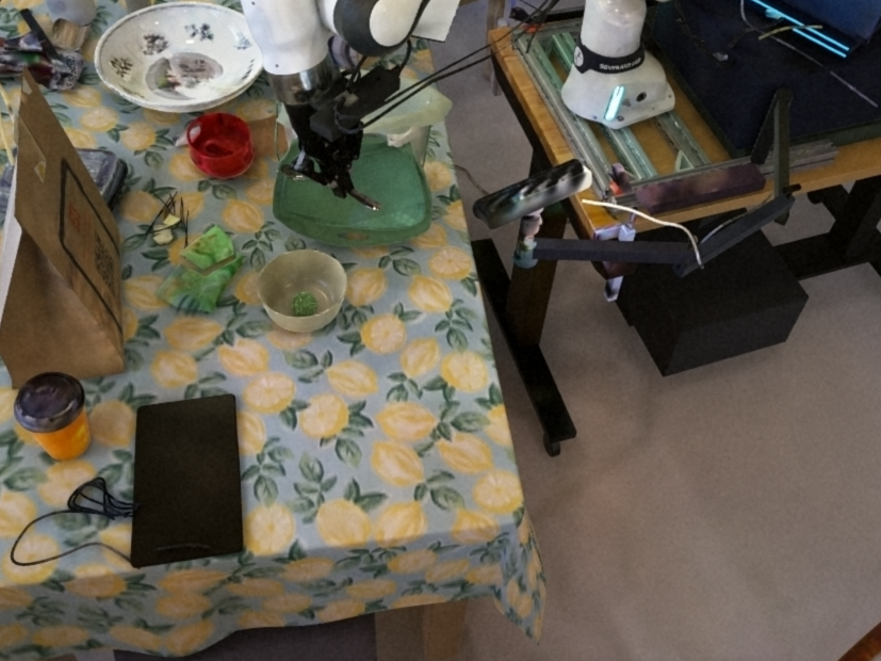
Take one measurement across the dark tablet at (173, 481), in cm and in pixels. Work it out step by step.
Real span ≈ 15.1 cm
Edge pixels: (133, 483), (240, 478)
Span in the image = √((240 − 133)² + (483 − 478)²) = 107 px
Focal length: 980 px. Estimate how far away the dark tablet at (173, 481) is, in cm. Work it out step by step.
Depth = focal length × real span / span in the image = 980 × 15.1 / 107 = 138.3 cm
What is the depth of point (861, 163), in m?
1.926
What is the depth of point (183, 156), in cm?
185.2
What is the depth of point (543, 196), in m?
1.300
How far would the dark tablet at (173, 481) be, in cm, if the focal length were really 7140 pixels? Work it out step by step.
Depth = focal length × real span / span in the image = 7140 × 15.1 / 107 = 1007.6 cm
